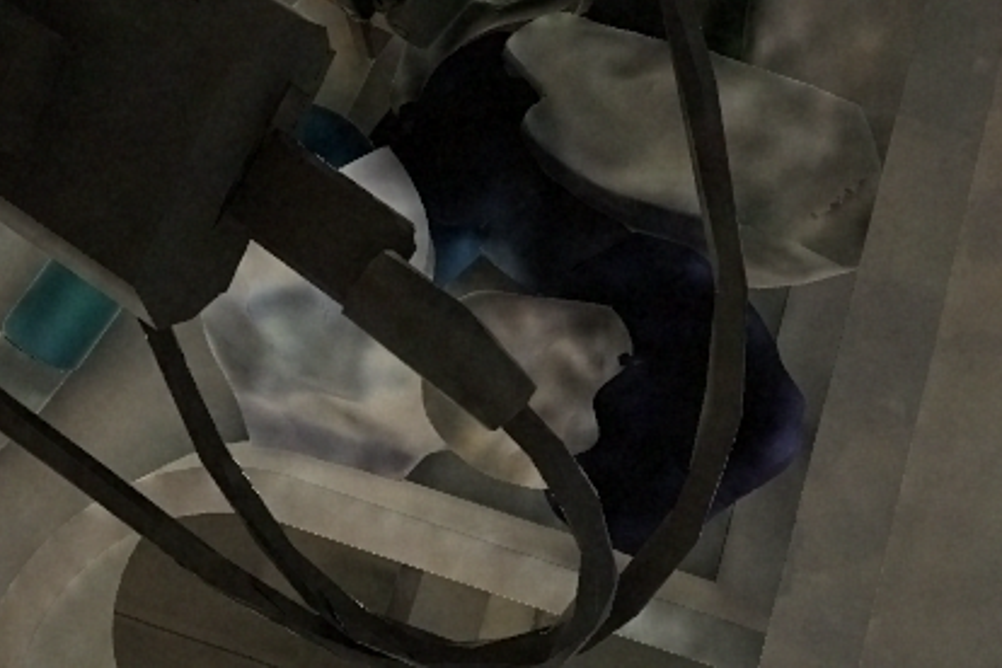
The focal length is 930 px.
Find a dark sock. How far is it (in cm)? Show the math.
Location: (523, 219)
Edges: (431, 75), (577, 263)
Apparent size = √((577 − 431)² + (263 − 75)²) = 238 px
Real size ≈ 7.4 cm
Depth = focal length × real size / apparent size = 930 × 7.4 / 238 = 28.9 cm
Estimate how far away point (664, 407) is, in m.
0.260
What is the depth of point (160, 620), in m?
0.870
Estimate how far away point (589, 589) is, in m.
0.110
